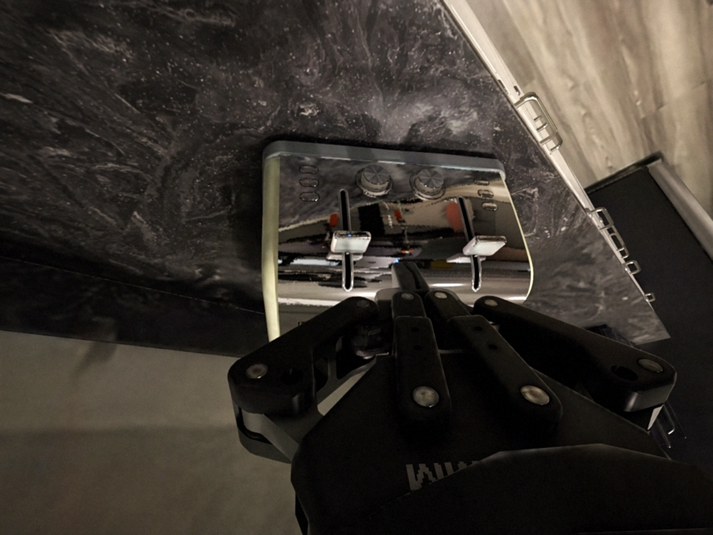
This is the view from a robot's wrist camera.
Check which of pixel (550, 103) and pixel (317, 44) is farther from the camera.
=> pixel (550, 103)
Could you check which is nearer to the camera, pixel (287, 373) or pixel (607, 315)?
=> pixel (287, 373)
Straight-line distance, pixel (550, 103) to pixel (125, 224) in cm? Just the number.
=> 147.2
